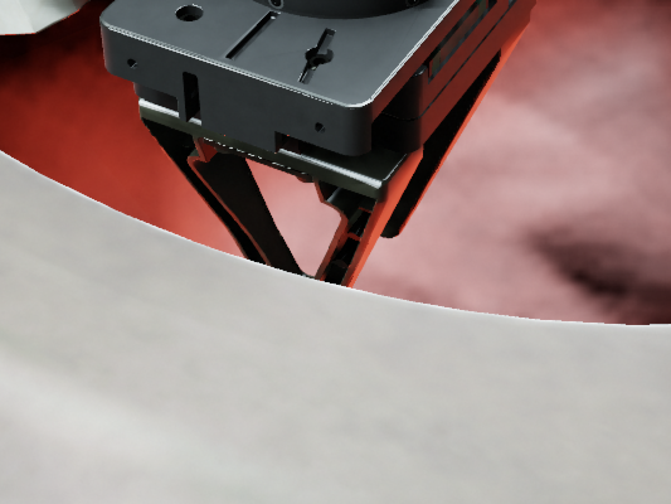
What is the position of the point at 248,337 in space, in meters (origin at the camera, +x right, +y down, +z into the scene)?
(-0.015, 0.015, 0.310)

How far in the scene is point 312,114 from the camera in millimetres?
353

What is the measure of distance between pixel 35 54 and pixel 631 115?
21.5 cm

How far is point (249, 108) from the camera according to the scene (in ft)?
1.19

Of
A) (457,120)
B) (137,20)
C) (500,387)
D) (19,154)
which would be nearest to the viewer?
(500,387)

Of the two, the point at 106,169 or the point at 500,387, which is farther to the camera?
the point at 106,169

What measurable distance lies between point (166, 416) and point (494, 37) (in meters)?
0.15

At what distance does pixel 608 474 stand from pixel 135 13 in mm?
144

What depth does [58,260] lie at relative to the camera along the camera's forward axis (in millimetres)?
317

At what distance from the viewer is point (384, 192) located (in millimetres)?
375

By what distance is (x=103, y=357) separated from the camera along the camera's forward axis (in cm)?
29.9

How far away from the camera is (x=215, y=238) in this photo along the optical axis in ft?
1.93

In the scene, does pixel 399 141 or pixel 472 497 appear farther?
pixel 399 141

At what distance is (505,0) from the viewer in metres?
0.40

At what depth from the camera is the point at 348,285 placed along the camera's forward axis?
420mm

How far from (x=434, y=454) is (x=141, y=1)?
13.1 cm

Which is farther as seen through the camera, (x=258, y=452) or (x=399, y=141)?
(x=399, y=141)

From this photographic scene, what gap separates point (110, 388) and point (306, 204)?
12.24 inches

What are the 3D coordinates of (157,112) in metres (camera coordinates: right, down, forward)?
(-0.039, -0.031, 0.393)

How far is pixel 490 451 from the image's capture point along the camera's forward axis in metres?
0.30

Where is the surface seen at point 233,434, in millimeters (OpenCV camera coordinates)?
(-17, 30, 290)

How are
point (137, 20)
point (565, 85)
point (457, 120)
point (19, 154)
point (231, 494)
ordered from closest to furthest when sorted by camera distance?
point (231, 494) < point (137, 20) < point (457, 120) < point (19, 154) < point (565, 85)
